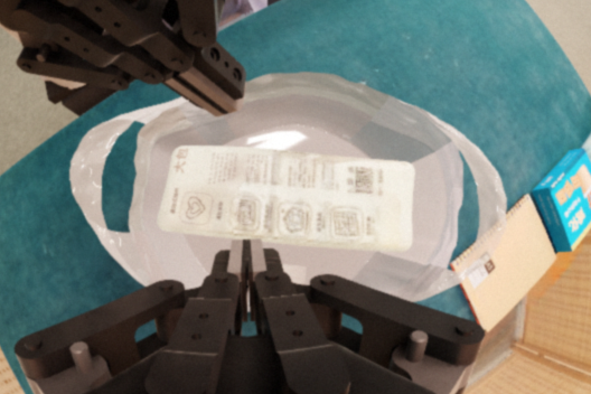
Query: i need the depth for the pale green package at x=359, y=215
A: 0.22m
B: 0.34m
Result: B: 0.34m
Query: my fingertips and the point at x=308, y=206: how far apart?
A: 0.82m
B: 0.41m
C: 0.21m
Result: C: 0.21m
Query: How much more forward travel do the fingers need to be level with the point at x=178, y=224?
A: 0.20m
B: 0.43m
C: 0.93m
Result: A: 0.20m
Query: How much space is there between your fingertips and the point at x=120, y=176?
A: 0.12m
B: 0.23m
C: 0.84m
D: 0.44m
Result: D: 0.44m
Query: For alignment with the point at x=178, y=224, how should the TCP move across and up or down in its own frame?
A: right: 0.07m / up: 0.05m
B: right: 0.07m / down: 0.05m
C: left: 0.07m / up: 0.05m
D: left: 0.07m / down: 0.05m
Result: D: left: 0.07m / down: 0.05m
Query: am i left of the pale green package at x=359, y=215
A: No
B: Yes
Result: B: Yes
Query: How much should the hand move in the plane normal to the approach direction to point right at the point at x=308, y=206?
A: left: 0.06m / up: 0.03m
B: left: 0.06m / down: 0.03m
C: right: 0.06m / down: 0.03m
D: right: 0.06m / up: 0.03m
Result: C: right: 0.06m / down: 0.03m
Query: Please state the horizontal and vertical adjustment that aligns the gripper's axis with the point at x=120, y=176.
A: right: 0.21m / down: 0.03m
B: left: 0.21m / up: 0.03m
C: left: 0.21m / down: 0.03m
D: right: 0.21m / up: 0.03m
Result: C: left: 0.21m / down: 0.03m
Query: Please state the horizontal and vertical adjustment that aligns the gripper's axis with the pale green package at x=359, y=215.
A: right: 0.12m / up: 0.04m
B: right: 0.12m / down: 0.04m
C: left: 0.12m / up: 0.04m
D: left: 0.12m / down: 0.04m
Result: B: right: 0.12m / down: 0.04m
